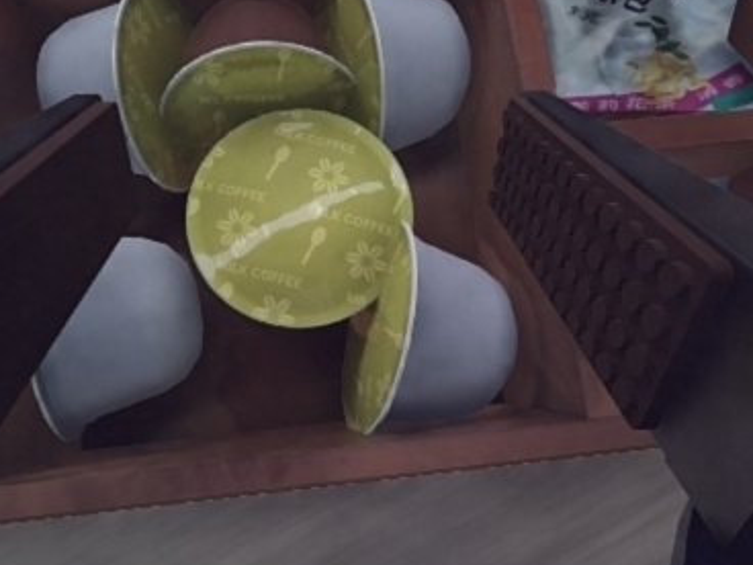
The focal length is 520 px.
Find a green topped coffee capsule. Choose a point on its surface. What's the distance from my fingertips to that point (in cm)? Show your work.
Where the fingertips would meet: pixel (313, 141), depth ≈ 9.8 cm
Green topped coffee capsule: pixel (340, 197), depth ≈ 12.1 cm
Forward = object depth - fingertip depth = 12.1 - 9.8 = 2.3 cm
Right of the fingertips ≈ 0.6 cm
Down from the fingertips ≈ 0.7 cm
Distance = sqrt(forward^2 + right^2 + down^2) = sqrt(2.3^2 + 0.6^2 + 0.7^2) = 2.5 cm
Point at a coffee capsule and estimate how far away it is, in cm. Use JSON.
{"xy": [359, 27], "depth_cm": 12.1}
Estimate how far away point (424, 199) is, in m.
0.159
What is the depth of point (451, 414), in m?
0.119
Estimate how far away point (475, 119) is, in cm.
14.7
